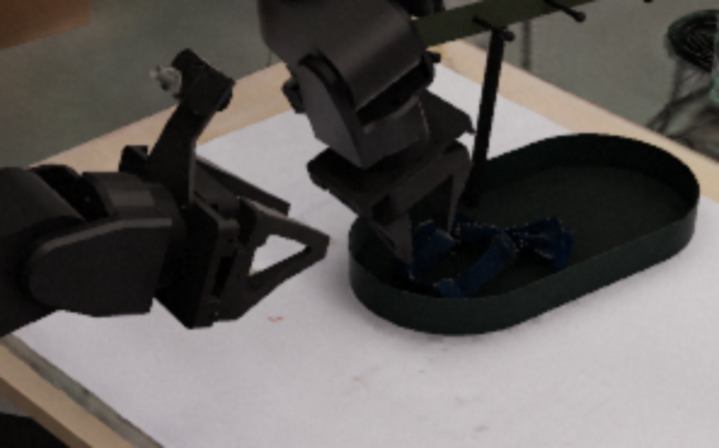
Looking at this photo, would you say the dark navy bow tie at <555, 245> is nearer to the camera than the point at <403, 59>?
Nope
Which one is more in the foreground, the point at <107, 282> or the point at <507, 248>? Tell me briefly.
The point at <107, 282>, I think.
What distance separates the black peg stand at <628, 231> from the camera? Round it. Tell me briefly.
About 151 cm from the camera.
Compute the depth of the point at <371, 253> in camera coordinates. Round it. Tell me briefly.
Roughly 148 cm.
